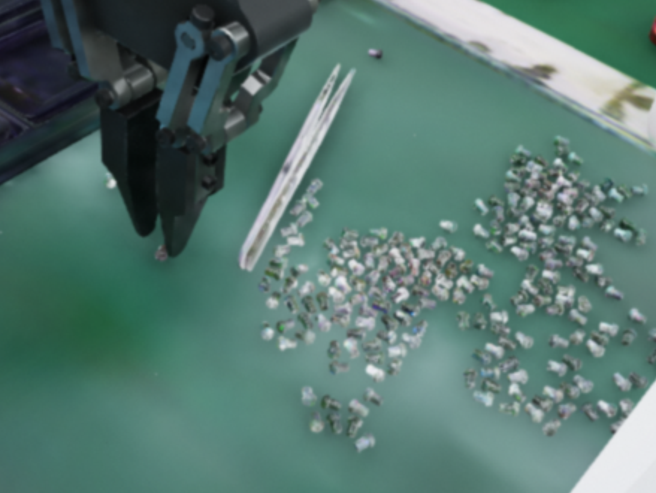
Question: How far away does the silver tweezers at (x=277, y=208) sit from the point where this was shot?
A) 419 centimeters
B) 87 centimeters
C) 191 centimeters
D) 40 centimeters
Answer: D

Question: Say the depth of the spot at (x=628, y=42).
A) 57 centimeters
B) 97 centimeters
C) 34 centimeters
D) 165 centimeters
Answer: A

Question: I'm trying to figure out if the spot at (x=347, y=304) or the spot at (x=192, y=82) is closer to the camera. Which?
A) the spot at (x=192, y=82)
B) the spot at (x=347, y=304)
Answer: A

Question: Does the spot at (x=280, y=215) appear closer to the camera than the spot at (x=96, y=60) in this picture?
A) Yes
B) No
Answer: B

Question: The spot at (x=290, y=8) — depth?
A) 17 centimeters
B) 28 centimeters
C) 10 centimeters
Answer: B

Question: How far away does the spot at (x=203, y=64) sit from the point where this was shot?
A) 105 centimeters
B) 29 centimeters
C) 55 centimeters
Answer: B

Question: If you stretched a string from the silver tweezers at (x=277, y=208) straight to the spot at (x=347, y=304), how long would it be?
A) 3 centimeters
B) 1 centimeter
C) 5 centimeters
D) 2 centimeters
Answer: C

